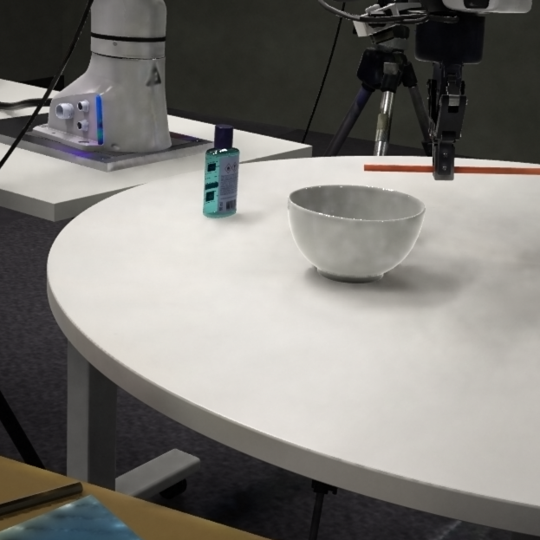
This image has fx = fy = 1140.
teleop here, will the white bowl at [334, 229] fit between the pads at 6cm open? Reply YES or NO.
NO
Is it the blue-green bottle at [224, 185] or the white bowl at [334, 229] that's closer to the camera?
The white bowl
